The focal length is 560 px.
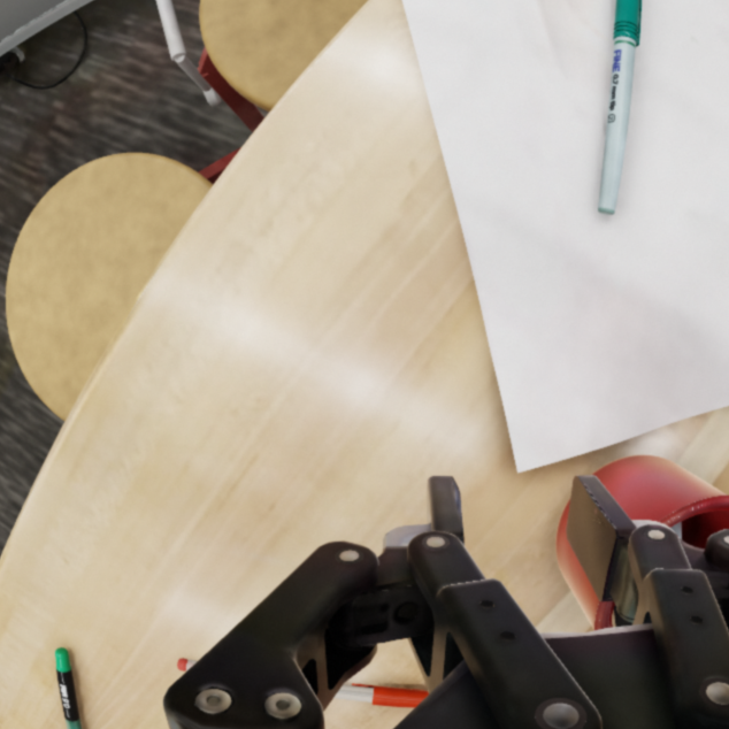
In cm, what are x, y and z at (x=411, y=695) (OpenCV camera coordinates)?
(2.3, 17.3, 25.7)

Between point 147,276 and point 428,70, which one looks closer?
point 428,70

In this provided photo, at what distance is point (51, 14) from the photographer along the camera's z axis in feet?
3.012

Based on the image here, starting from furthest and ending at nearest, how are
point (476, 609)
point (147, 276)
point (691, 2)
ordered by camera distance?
point (147, 276)
point (691, 2)
point (476, 609)

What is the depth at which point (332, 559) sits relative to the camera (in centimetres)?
10.9

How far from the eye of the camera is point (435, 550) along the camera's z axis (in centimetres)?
11.2

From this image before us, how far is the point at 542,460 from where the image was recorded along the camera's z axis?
23.2cm

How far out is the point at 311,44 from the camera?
541 mm

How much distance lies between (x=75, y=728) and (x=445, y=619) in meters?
0.333

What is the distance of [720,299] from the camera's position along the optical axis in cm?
23.2

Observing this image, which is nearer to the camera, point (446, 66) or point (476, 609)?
point (476, 609)

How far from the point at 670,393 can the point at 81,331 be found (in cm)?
59.2

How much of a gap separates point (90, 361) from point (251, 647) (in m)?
0.596

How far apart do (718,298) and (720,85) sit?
0.364 feet

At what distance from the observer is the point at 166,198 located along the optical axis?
56.9 cm

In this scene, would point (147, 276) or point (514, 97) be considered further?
point (147, 276)

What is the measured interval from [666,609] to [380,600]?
0.056 meters

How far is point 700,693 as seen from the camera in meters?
0.059

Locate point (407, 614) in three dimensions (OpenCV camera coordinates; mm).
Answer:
(9, 53, 111)

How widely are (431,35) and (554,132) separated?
0.073 m

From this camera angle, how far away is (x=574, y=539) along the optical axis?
0.497 ft

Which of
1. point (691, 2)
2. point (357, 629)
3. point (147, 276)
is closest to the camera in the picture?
point (357, 629)

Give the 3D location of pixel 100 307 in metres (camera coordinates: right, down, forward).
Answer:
(-0.299, -0.065, 0.587)
